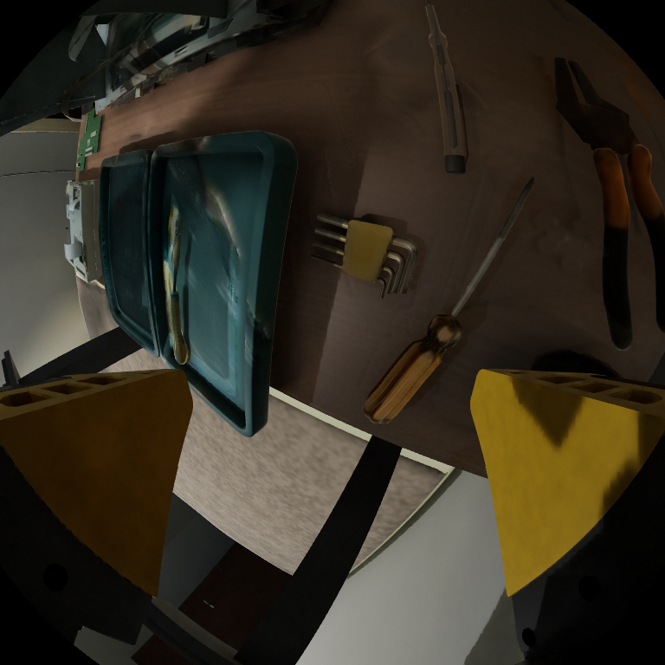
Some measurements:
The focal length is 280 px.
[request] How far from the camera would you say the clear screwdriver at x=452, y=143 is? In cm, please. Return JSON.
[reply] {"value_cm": 9.6}
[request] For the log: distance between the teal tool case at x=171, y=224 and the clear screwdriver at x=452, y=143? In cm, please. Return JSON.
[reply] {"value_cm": 19.6}
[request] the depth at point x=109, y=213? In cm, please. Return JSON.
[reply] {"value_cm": 23.0}
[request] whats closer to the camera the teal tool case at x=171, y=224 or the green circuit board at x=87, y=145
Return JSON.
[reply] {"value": "teal tool case"}
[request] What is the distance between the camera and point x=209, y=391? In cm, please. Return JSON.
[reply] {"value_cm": 22.1}
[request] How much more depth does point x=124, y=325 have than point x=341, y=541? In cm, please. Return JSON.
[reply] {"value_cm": 6.9}
